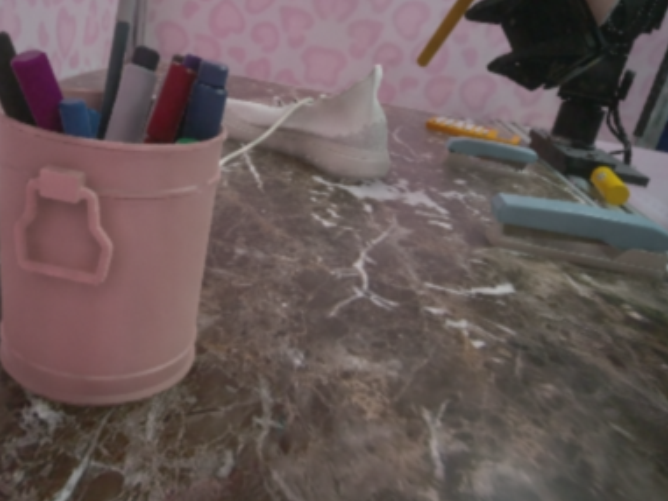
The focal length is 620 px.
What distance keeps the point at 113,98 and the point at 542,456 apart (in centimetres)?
25.5

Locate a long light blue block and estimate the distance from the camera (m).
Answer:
(621, 242), 0.544 m

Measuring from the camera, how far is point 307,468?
245 millimetres

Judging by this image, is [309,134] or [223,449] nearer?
[223,449]

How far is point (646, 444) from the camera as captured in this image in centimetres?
31.5

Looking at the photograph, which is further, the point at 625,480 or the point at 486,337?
the point at 486,337

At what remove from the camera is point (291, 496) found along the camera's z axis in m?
0.23

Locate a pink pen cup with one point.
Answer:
[120, 254]

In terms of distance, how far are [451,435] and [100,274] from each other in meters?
0.17

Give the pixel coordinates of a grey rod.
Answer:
(118, 41)

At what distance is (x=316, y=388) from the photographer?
0.973 feet

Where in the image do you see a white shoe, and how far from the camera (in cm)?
(341, 137), 64.0 cm

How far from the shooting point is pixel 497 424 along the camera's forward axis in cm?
30.2

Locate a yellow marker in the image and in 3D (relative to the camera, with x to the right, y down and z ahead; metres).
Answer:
[444, 30], at (0.089, -0.180, 0.523)

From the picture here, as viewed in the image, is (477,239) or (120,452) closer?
(120,452)

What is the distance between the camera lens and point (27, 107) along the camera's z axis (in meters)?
0.22

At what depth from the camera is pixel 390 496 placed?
241mm

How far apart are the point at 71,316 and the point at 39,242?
0.03 meters

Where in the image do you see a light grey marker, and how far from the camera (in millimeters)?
(123,121), 272 millimeters

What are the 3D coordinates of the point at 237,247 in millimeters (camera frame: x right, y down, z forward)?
(-69, -2, 431)

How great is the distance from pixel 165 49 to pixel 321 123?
0.72 meters

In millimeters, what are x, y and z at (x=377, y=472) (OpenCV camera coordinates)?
(17, 90, 252)

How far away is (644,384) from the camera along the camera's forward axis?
0.37 m
